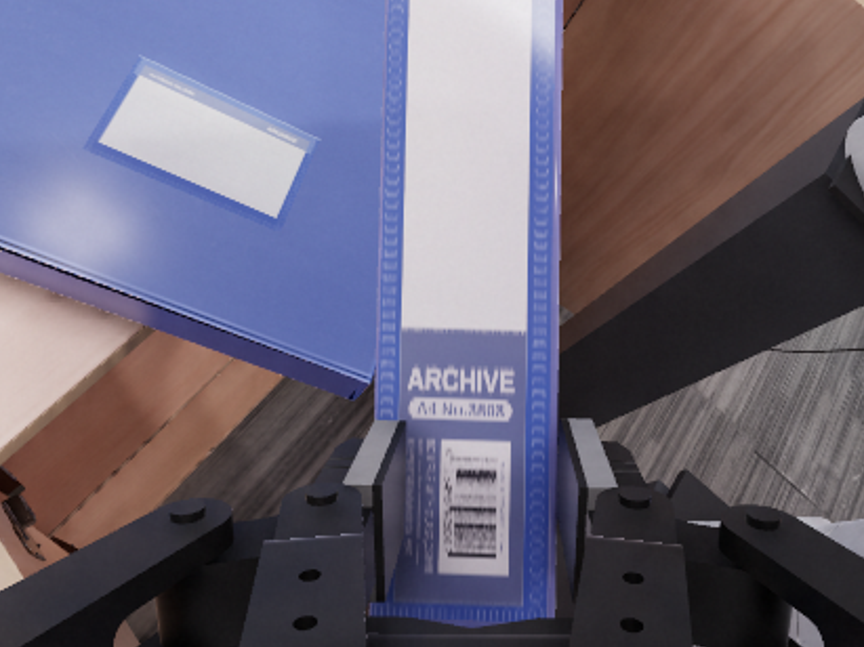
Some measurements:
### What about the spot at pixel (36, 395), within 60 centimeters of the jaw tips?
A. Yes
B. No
A. Yes

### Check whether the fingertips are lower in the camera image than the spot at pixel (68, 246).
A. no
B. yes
B. yes

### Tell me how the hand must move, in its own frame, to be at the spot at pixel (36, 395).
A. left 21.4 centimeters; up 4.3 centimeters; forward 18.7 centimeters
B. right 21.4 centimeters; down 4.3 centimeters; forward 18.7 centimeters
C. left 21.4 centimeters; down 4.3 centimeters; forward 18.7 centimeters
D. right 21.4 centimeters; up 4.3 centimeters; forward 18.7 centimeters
C. left 21.4 centimeters; down 4.3 centimeters; forward 18.7 centimeters

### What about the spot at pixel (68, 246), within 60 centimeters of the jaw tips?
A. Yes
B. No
A. Yes

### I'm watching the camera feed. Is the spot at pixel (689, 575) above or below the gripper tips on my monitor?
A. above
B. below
B. below

